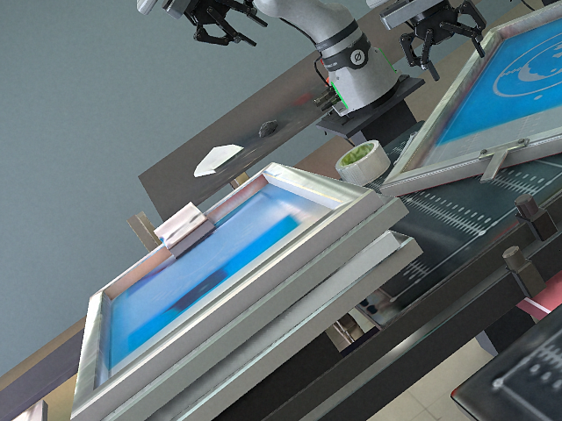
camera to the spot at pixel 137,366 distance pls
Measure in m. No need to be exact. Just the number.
1.0
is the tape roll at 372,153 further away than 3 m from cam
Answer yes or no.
No.
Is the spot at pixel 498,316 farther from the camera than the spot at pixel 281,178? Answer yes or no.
No.
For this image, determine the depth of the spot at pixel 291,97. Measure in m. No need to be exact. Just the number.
2.6
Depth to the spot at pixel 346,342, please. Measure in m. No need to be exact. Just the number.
2.8
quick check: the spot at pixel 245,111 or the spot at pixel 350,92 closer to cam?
spot at pixel 350,92
